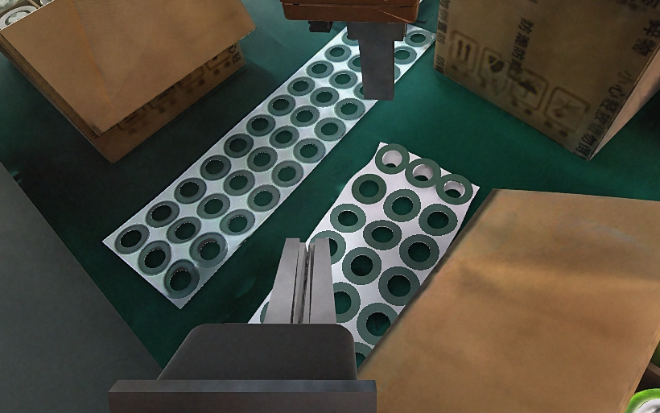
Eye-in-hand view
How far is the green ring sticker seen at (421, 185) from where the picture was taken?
36.3 centimeters.
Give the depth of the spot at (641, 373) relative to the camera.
13.6 centimeters.
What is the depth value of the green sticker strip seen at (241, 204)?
38.5 centimeters.
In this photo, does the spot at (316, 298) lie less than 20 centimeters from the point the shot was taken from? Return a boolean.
True
